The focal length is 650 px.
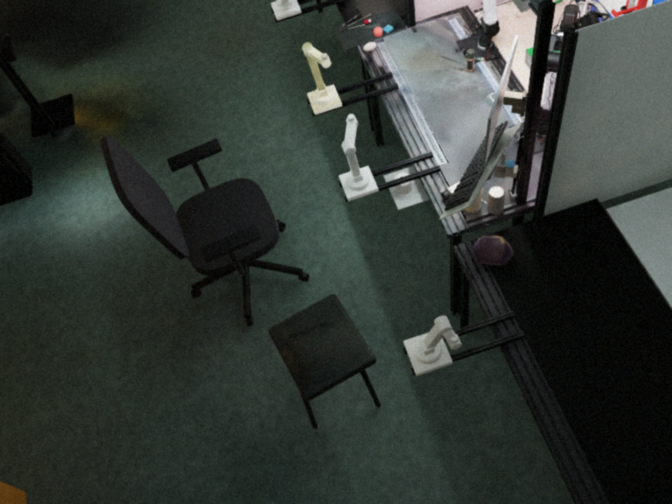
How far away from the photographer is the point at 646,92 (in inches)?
84.24

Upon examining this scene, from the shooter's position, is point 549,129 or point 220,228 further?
point 220,228

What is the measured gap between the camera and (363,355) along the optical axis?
2696 mm

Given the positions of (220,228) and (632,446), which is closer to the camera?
(632,446)

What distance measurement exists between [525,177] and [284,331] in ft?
3.851

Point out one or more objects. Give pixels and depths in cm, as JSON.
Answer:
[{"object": "cylindrical canister", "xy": [493, 199], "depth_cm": 253.0}, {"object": "keyboard", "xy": [466, 189], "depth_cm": 220.6}]

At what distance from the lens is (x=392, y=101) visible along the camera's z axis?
3037mm

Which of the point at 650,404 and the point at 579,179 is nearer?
the point at 650,404

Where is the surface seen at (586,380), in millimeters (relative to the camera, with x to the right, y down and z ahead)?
(847, 433, 2212)

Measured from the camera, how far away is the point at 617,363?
222.6 centimetres

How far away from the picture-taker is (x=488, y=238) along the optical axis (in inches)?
96.93

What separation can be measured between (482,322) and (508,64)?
894 millimetres

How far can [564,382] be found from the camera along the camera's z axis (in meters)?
2.219

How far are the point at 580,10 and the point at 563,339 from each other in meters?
1.395

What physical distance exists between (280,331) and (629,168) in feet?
5.051

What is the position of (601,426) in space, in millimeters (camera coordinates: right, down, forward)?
(862, 566, 2124)

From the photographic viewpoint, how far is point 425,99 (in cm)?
301.0

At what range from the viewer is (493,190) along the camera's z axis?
8.345ft
